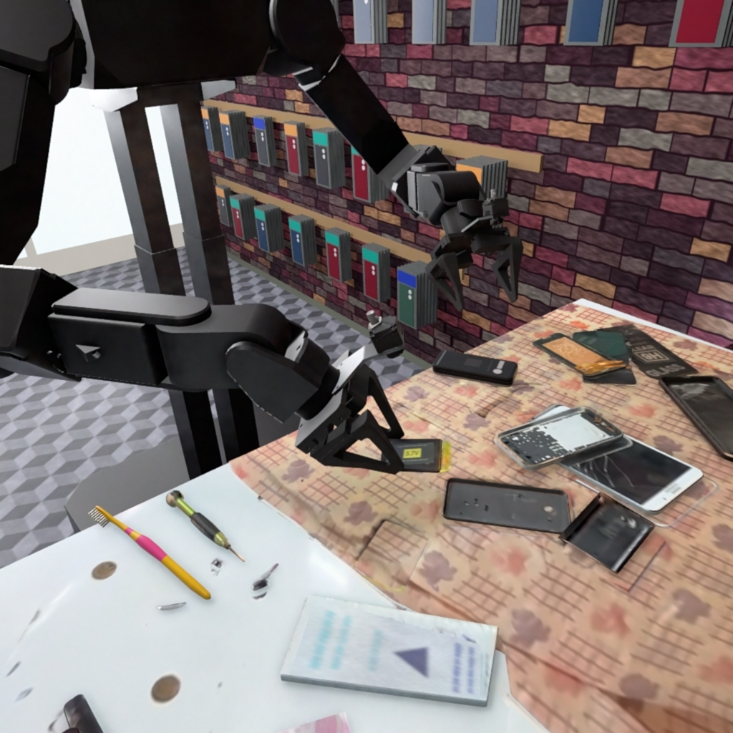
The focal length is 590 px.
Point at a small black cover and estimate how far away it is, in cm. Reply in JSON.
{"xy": [608, 535], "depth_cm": 59.9}
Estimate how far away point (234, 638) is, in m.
0.515
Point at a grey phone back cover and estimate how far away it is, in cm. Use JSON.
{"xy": [487, 501], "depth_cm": 64.7}
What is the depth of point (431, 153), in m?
1.033
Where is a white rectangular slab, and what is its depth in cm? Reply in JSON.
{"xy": [368, 652], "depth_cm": 48.9}
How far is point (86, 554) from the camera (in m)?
0.604
